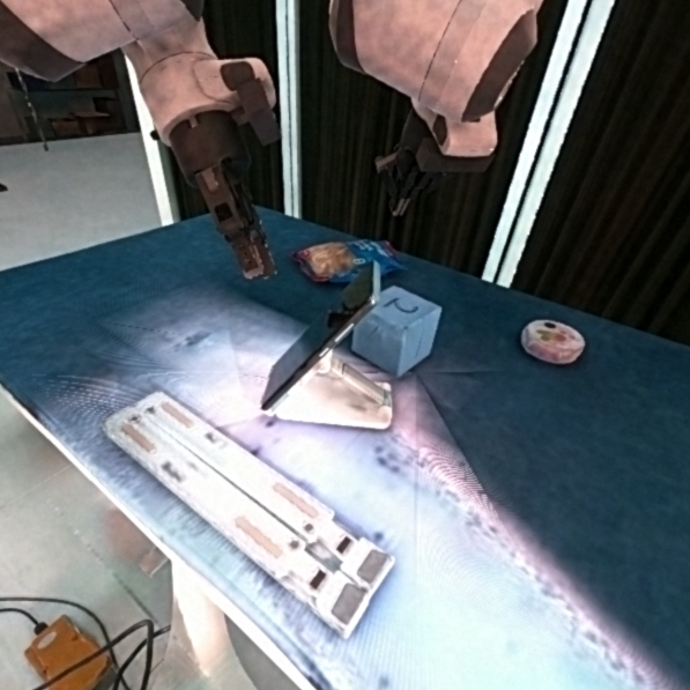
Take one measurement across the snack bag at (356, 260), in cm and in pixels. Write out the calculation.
True size: about 16.4 cm
Endpoints: (300, 266), (396, 256)
Apparent size = sqrt((396 - 300)^2 + (266 - 256)^2) = 97 px
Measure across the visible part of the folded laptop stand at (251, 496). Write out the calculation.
True size: about 6.2 cm
Endpoints: (222, 532), (273, 470)
Apparent size = sqrt((273 - 222)^2 + (532 - 470)^2) = 80 px
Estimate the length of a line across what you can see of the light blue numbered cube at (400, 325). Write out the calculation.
True size: about 9.3 cm
Endpoints: (377, 365), (418, 296)
Apparent size = sqrt((418 - 377)^2 + (365 - 296)^2) = 80 px
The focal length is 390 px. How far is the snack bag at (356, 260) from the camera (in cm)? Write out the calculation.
Distance = focal length * true size / apparent size = 390 * 16.4 / 97 = 65.9 cm
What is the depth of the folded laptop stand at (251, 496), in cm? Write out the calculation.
Distance = focal length * true size / apparent size = 390 * 6.2 / 80 = 30.2 cm
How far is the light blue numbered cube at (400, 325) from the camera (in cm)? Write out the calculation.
Distance = focal length * true size / apparent size = 390 * 9.3 / 80 = 45.3 cm
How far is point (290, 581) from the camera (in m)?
0.27
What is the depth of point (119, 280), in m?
0.59
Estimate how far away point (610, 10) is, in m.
0.58
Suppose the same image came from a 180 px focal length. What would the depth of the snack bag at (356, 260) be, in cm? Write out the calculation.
Distance = focal length * true size / apparent size = 180 * 16.4 / 97 = 30.4 cm
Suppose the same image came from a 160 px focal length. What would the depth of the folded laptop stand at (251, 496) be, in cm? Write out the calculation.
Distance = focal length * true size / apparent size = 160 * 6.2 / 80 = 12.4 cm
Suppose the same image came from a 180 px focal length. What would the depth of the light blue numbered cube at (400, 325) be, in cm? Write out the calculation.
Distance = focal length * true size / apparent size = 180 * 9.3 / 80 = 20.9 cm
